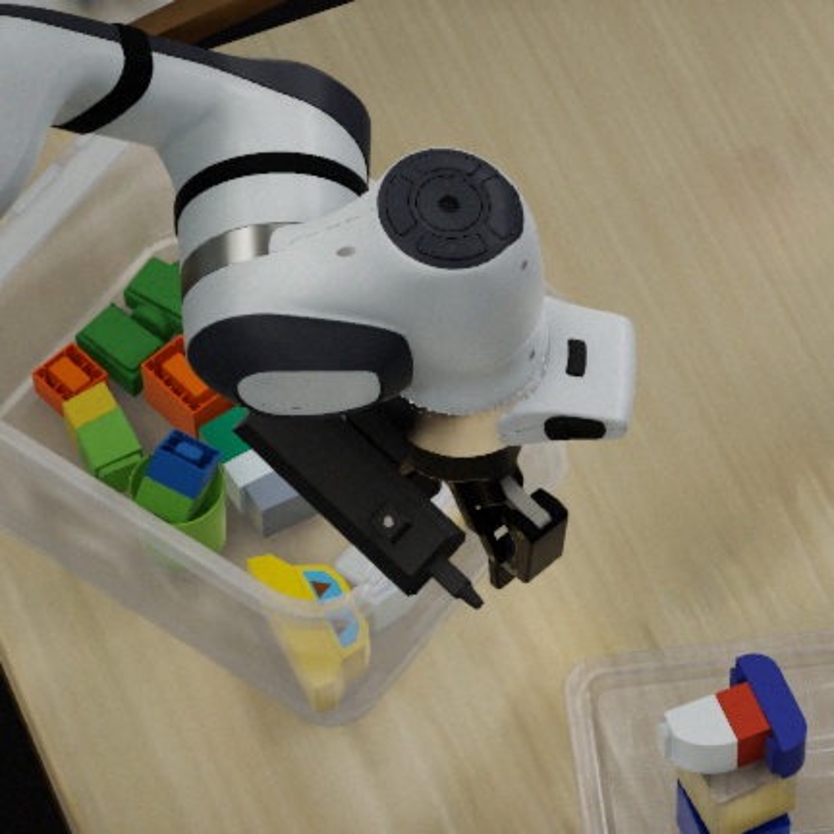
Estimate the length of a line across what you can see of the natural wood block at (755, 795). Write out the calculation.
True span ≈ 5.9 cm
Edges: (691, 801), (795, 792)
Span in pixels = sqrt((795 - 691)^2 + (801 - 792)^2) = 104 px
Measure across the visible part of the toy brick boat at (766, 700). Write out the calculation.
True span ≈ 7.0 cm
Edges: (745, 654), (799, 770)
Span in pixels = sqrt((799 - 745)^2 + (770 - 654)^2) = 128 px
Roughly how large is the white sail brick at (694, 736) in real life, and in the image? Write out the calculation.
True span ≈ 4.3 cm
Edges: (683, 704), (709, 774)
Span in pixels = sqrt((709 - 683)^2 + (774 - 704)^2) = 75 px
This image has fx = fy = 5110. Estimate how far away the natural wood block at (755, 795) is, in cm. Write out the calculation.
Distance = focal length * true span / span in pixels = 5110 * 5.9 / 104 = 289.9 cm
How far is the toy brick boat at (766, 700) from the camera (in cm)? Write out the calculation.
Distance = focal length * true span / span in pixels = 5110 * 7.0 / 128 = 279.5 cm
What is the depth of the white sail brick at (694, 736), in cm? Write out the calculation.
Distance = focal length * true span / span in pixels = 5110 * 4.3 / 75 = 293.0 cm
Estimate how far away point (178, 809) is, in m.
2.895
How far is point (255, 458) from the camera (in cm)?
298.1
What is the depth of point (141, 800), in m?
2.897
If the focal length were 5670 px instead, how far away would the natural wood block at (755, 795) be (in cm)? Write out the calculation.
Distance = focal length * true span / span in pixels = 5670 * 5.9 / 104 = 321.7 cm
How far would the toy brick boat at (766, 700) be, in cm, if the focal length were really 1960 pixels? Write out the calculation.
Distance = focal length * true span / span in pixels = 1960 * 7.0 / 128 = 107.2 cm
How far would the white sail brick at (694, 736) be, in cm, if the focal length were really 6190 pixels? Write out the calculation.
Distance = focal length * true span / span in pixels = 6190 * 4.3 / 75 = 354.9 cm
